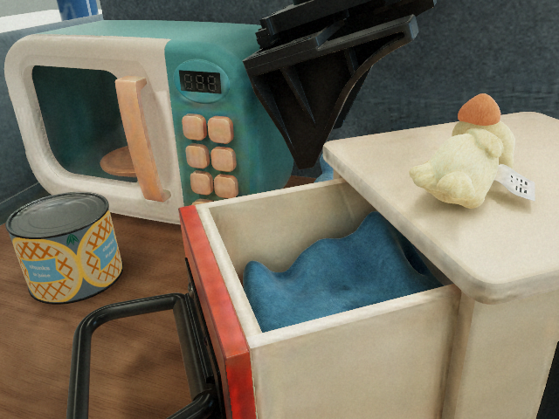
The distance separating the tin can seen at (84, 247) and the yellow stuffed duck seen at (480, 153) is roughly 24.0 cm.
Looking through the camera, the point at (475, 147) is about 19.7 cm away.
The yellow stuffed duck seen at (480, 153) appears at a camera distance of 19.5 cm.
